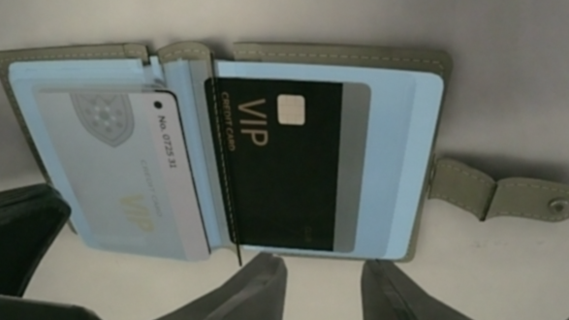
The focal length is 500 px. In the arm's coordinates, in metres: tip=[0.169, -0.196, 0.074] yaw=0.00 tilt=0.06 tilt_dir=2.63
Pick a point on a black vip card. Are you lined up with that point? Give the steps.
Black vip card: pixel (293, 154)
Spot straight below the gripper: (332, 152)
Error right in the picture: about -0.014 m
Error up in the picture: about -0.001 m
Picture right, in the arm's axes = (cos(yaw), sin(yaw)) = (cos(0.00), sin(0.00)) = (1.000, 0.000)
Picture up, in the arm's axes = (-sin(yaw), cos(yaw)) = (0.000, 1.000)
Move = error right * picture right + error up * picture up = -0.014 * (1.000, 0.000) + (-0.001) * (0.000, 1.000) = (-0.014, -0.001) m
Goal = tip + move = (0.169, -0.196) + (-0.014, -0.001) = (0.155, -0.197) m
Length of the move = sqrt((-0.014)^2 + (-0.001)^2) = 0.014 m
Lined up (within 0.02 m)? 0.014 < 0.02, so yes
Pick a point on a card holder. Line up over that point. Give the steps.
Card holder: pixel (117, 157)
Spot straight below the gripper: (332, 152)
Error right in the picture: about -0.077 m
Error up in the picture: about 0.002 m
Picture right, in the arm's axes = (cos(yaw), sin(yaw)) = (cos(0.00), sin(0.00)) = (1.000, 0.000)
Picture up, in the arm's axes = (-sin(yaw), cos(yaw)) = (0.000, 1.000)
Move = error right * picture right + error up * picture up = -0.077 * (1.000, 0.000) + 0.002 * (0.000, 1.000) = (-0.077, 0.002) m
Goal = tip + move = (0.169, -0.196) + (-0.077, 0.002) = (0.092, -0.194) m
Length of the move = sqrt((-0.077)^2 + 0.002^2) = 0.077 m
Lined up already (within 0.02 m)? 0.077 >= 0.02, so no
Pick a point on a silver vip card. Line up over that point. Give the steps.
Silver vip card: pixel (190, 227)
Spot straight below the gripper: (332, 152)
Error right in the picture: about -0.055 m
Error up in the picture: about -0.034 m
Picture right, in the arm's axes = (cos(yaw), sin(yaw)) = (cos(0.00), sin(0.00)) = (1.000, 0.000)
Picture up, in the arm's axes = (-sin(yaw), cos(yaw)) = (0.000, 1.000)
Move = error right * picture right + error up * picture up = -0.055 * (1.000, 0.000) + (-0.034) * (0.000, 1.000) = (-0.055, -0.034) m
Goal = tip + move = (0.169, -0.196) + (-0.055, -0.034) = (0.114, -0.230) m
Length of the move = sqrt((-0.055)^2 + (-0.034)^2) = 0.065 m
Lined up already (within 0.02 m)? 0.065 >= 0.02, so no
